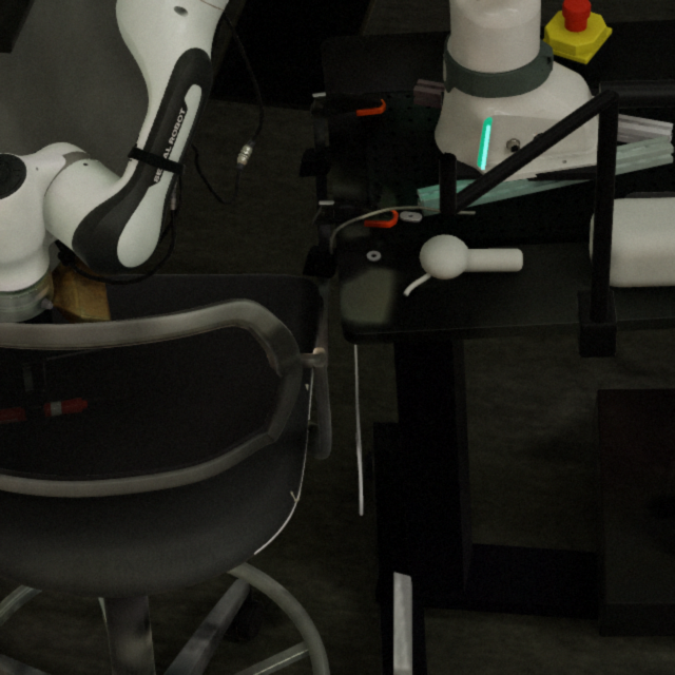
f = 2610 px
Out of the surface at (533, 5) and the surface at (643, 338), which is closer in?
the surface at (533, 5)
distance from camera to the black chair @ (178, 440)?
roughly 2.84 meters
Looking at this photo, what's the depth of the white ball handle @ (436, 251)?
roughly 3.16 meters
Would the surface at (24, 227) be more than 2 meters from the camera in this shot?
yes
Compute the depth of the surface at (71, 477) in camera coordinates.
roughly 2.86 meters
Estimate how far from the lens the surface at (351, 559) is.
roughly 3.97 meters
Find the depth of the surface at (485, 20).
roughly 3.14 meters
The surface at (83, 482) — depth?
roughly 2.86 meters
